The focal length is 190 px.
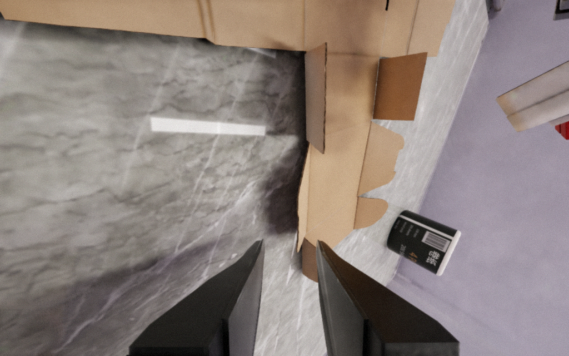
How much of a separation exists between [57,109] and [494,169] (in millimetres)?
702

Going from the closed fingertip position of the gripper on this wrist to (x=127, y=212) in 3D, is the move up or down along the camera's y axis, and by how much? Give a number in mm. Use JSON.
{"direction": "up", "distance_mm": 41}

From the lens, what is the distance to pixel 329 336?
0.095 m

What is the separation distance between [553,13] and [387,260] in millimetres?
613

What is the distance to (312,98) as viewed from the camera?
0.122 metres

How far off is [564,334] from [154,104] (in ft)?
2.614

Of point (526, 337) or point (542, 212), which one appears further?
point (526, 337)

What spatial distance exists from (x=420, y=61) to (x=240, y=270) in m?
0.212

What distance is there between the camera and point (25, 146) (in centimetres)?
7.0

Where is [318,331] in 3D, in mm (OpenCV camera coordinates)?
(59, 266, 335)

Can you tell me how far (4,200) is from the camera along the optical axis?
0.232 feet

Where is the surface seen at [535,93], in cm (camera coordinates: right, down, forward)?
(13.1, -4.4, 10.1)

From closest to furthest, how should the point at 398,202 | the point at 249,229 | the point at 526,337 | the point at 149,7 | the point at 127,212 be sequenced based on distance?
the point at 149,7 → the point at 127,212 → the point at 249,229 → the point at 398,202 → the point at 526,337

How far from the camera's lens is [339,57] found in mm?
150

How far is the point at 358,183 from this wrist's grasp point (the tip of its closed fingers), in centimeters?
15.7

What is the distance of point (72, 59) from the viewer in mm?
71

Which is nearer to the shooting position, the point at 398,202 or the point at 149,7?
the point at 149,7

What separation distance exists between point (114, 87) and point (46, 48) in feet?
0.063

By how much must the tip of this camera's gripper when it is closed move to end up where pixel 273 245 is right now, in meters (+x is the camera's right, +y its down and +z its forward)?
(-0.014, 0.005, 0.049)

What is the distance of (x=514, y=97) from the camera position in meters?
0.107

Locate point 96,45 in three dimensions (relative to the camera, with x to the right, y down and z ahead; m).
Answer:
(-0.071, -0.050, 0.073)

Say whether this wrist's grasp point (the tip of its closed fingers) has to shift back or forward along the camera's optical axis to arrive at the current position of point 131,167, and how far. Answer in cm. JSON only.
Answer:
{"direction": "back", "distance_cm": 3.9}

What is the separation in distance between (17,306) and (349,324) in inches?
5.37

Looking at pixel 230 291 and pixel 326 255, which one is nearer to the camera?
pixel 230 291

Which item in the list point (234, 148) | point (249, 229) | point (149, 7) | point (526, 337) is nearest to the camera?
point (149, 7)

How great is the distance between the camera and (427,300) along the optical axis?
58.4cm

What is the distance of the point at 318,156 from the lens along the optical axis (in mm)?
169
